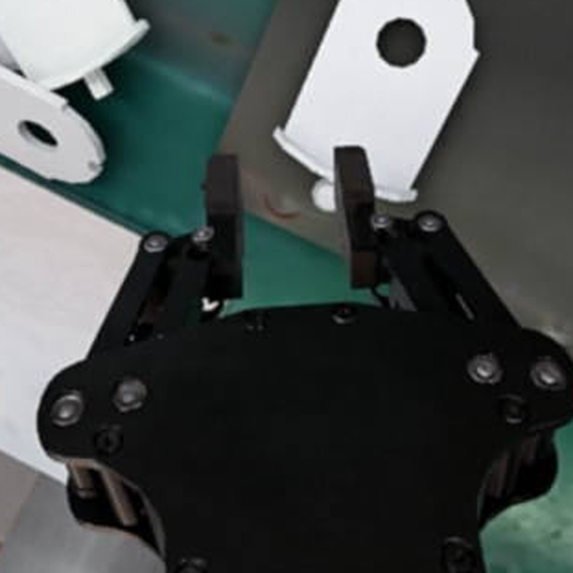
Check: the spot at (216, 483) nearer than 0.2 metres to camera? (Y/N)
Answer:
Y.
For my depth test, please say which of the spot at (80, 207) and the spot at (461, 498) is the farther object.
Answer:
spot at (80, 207)
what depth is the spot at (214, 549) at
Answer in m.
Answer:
0.109
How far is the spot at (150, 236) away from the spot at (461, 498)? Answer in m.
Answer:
0.081
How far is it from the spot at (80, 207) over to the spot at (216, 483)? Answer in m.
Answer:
0.220
